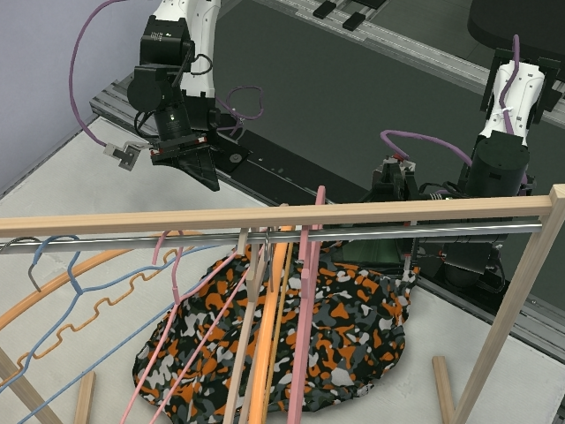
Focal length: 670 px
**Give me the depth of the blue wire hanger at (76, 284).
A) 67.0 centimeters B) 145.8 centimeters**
A)

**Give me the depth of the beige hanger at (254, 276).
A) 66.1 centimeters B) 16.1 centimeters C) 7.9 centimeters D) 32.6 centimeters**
A)

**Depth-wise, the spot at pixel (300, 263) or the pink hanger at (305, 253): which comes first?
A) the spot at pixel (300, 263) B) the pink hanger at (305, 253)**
B)

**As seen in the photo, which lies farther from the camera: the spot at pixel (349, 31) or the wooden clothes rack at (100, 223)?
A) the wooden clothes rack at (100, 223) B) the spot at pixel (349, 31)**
B)

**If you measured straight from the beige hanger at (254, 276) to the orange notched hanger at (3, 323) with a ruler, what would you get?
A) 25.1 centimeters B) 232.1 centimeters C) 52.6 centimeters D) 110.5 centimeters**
A)

